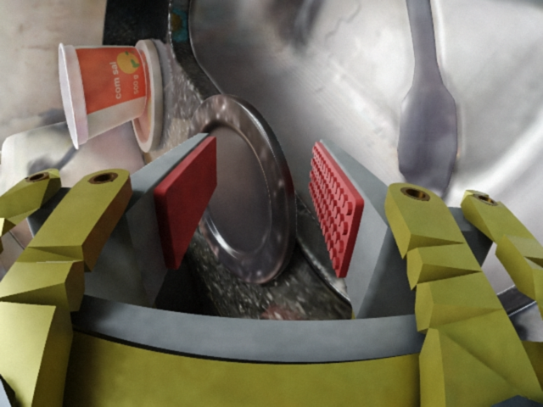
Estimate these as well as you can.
Question: Is the tub lid located at (152, 136) leftwards compared to the claw?
a: Yes
b: No
Answer: a

Question: The gripper must shift which way to line up with the plastic container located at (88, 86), left or right?
a: right
b: left
Answer: b

Question: how far ahead of the gripper tips is the grey serving spoon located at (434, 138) along its axis
a: 2.9cm
b: 6.2cm
Answer: b

